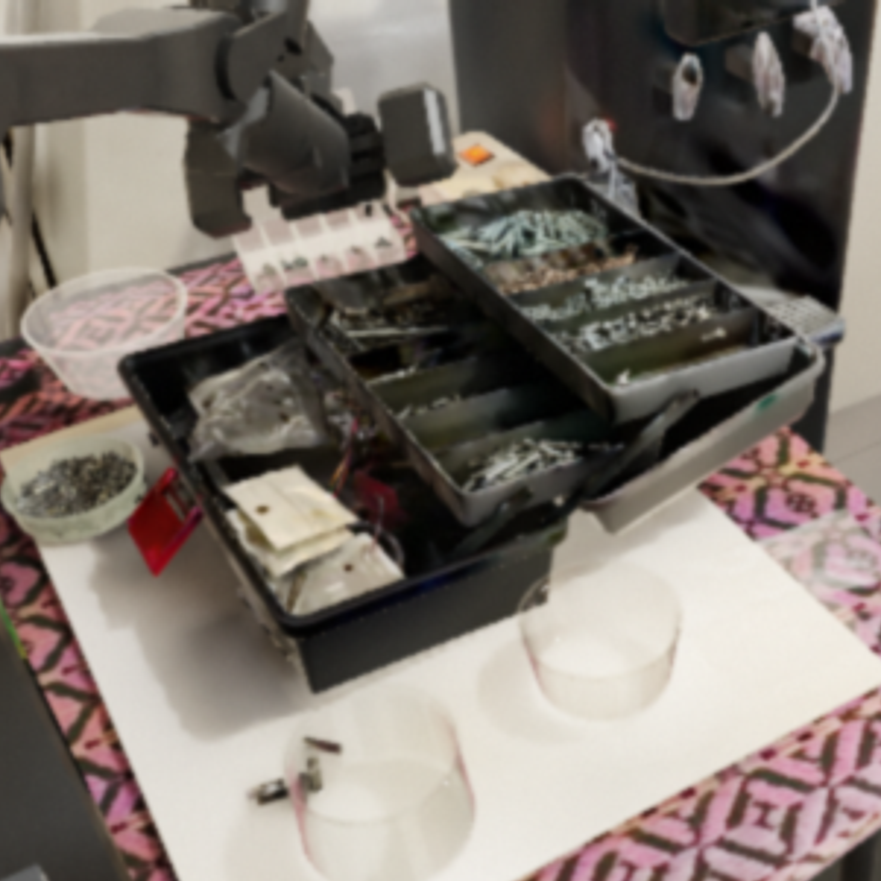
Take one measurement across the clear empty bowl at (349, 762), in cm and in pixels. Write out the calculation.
Actual span ~ 8.5 cm
Opposite edges: (296, 814), (464, 763)
Apparent span = sqrt((464 - 296)**2 + (814 - 763)**2) = 176 px
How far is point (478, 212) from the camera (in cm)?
97.8
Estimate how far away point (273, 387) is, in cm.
88.7
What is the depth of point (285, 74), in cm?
85.5
